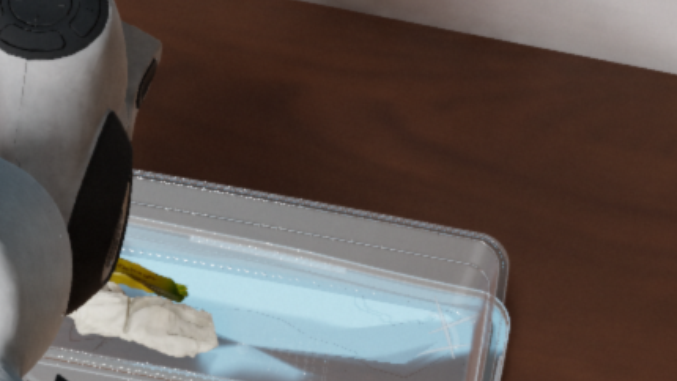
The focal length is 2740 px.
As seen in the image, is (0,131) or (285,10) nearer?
(0,131)

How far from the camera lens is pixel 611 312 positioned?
183.2cm

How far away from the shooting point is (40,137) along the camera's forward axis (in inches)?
53.86

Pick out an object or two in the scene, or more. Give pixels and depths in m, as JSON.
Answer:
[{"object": "clear plastic bin", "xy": [476, 284], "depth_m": 1.773}]

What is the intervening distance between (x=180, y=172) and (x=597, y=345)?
0.304m

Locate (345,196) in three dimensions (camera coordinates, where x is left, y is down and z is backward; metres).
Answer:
(-0.005, 0.004, -1.855)

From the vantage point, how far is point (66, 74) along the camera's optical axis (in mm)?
1368

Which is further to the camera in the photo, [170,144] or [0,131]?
[170,144]

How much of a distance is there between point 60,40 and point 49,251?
0.272 m

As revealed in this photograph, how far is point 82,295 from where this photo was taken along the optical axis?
1.393m

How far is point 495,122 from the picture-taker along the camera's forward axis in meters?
1.887

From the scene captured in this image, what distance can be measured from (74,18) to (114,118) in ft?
0.207

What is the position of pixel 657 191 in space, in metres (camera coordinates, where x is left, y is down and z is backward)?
(-0.218, 0.001, -1.874)

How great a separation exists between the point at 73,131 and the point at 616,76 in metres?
0.628

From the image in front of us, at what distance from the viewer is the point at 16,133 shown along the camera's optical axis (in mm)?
1367

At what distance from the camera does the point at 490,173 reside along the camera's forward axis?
1870 mm

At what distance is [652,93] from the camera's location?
1.906m
